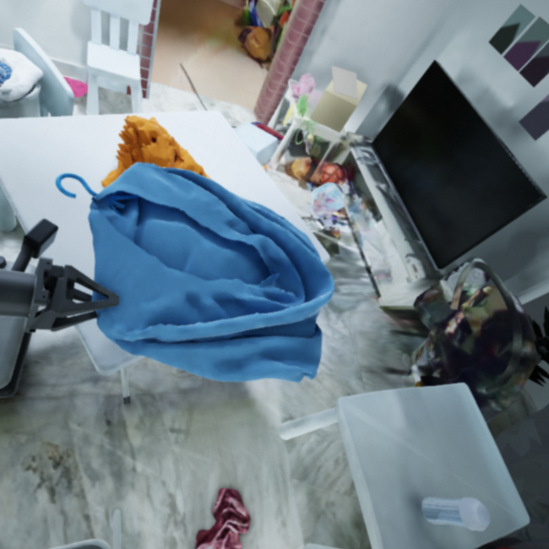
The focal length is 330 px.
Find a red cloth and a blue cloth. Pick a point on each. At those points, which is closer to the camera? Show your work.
Red cloth: at (207, 540), depth ≈ 118.8 cm
Blue cloth: at (209, 295), depth ≈ 60.2 cm
Depths: 60.2 < 118.8
Closer to the camera: blue cloth
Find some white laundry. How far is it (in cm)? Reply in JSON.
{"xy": [22, 85], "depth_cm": 112.1}
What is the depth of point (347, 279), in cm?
219.9
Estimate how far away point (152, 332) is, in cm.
50.3
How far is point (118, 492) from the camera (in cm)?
116.0
